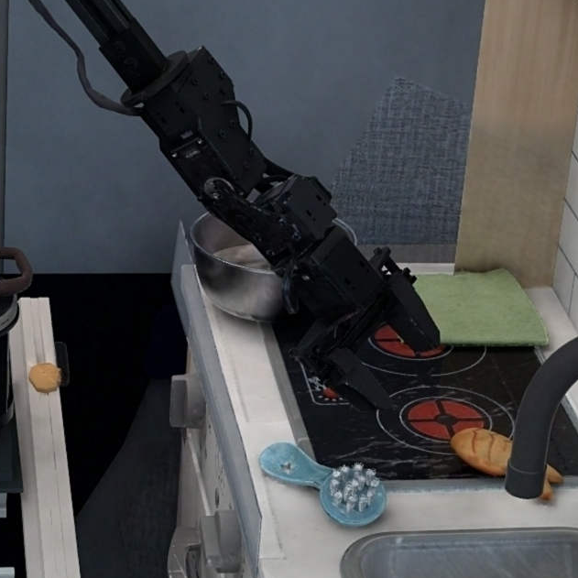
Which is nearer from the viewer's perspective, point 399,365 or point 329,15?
point 399,365

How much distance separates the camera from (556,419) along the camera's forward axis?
1504 mm

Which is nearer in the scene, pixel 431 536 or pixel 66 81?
pixel 431 536

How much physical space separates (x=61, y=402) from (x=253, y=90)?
302 mm

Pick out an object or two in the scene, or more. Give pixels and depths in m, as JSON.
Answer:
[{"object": "orange fish", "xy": [483, 450], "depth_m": 1.422}, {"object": "light blue brush", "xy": [353, 497], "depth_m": 1.358}, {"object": "oven knob", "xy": [224, 525], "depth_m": 1.445}]

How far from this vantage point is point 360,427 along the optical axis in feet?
4.84

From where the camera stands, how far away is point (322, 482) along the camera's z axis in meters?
1.39

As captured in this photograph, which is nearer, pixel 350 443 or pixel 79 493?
pixel 350 443

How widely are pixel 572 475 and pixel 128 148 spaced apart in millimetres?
474

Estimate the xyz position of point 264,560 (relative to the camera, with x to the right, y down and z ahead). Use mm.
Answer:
(-15, 161, 1332)

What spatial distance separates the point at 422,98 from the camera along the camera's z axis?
1743 mm

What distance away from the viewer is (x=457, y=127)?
1.76 meters

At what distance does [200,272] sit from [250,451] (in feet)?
0.66

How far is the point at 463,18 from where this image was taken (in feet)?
5.64

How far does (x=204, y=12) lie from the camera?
1.68 m

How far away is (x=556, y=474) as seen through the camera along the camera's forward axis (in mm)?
1427

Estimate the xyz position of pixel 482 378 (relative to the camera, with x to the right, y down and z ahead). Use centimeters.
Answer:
(13.3, 6.2, 154.8)

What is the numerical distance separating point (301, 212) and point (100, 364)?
510 mm
